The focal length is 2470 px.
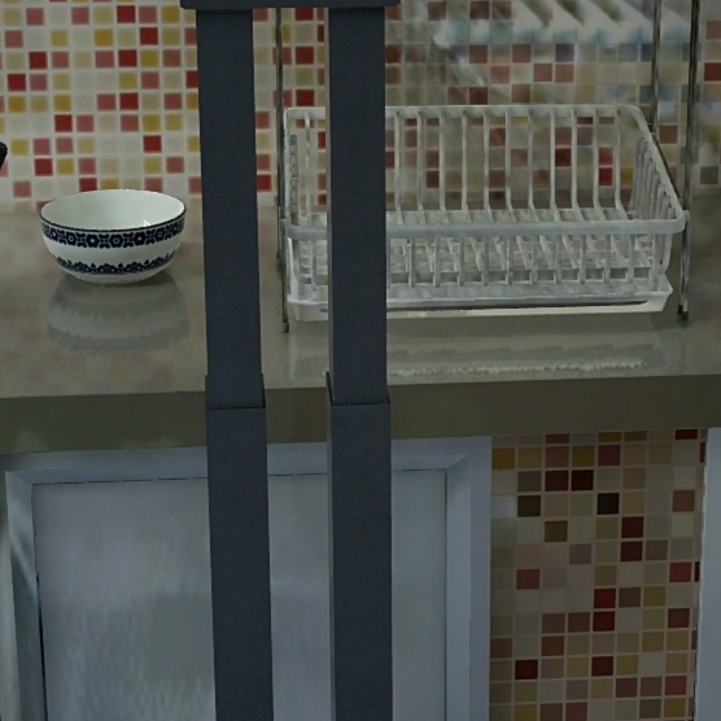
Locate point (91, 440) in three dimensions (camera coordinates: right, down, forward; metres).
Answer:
(-0.250, 0.074, 2.311)

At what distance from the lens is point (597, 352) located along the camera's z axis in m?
2.388

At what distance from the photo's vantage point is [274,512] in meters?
2.379

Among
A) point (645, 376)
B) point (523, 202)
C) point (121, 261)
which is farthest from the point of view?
point (523, 202)

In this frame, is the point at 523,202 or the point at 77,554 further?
the point at 523,202

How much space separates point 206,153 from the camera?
1.792 m

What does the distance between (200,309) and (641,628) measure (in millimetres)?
550

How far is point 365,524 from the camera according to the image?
1.897 meters

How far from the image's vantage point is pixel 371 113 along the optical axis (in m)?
1.790

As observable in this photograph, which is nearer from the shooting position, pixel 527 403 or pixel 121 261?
pixel 527 403

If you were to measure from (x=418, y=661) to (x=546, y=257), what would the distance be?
429mm

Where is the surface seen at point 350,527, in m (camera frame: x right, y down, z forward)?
(-0.007, 0.128, 1.897)

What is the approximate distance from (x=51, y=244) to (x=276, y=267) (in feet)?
0.790

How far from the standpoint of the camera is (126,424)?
2.308 metres

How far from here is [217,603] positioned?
191.2cm

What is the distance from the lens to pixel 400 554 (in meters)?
2.403

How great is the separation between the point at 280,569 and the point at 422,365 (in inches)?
9.63
